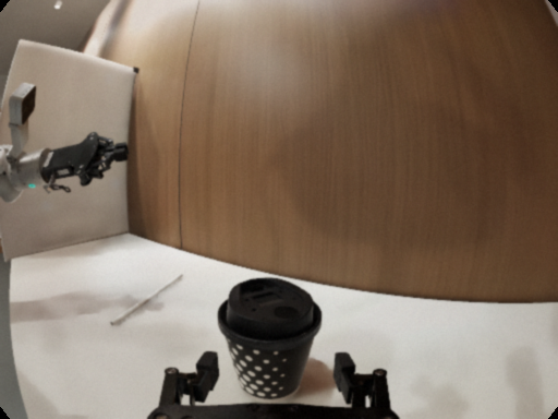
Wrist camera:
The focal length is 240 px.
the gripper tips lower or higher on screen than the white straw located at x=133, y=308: lower
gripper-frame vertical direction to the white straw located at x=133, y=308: down
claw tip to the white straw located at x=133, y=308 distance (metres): 0.298
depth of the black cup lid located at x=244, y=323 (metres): 0.156
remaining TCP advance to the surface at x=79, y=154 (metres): 0.108
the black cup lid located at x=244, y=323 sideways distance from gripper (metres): left by 0.023
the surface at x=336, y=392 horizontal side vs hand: right
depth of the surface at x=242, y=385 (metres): 0.175
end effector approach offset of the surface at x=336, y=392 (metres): 0.071
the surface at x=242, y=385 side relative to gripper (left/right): left
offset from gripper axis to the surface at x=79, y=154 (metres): left by 0.286, up by 0.187
